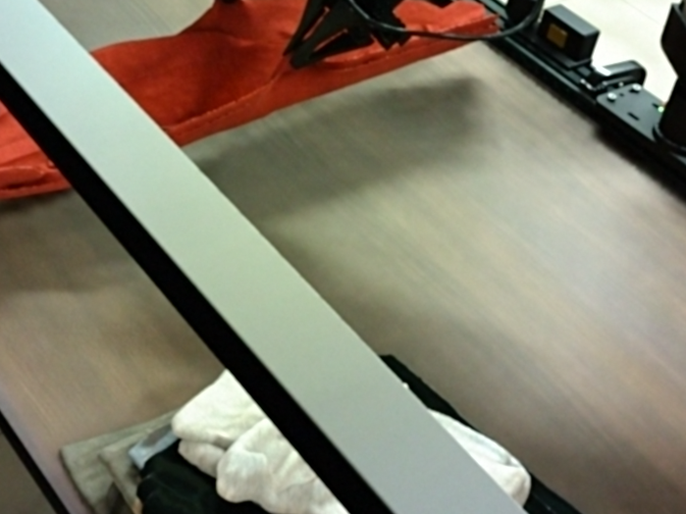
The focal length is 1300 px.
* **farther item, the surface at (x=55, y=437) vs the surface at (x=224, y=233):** The surface at (x=55, y=437)
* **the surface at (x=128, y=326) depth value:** 106.9 centimeters
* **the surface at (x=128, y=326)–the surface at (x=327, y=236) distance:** 22.3 centimeters
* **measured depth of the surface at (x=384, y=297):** 114.9 centimeters
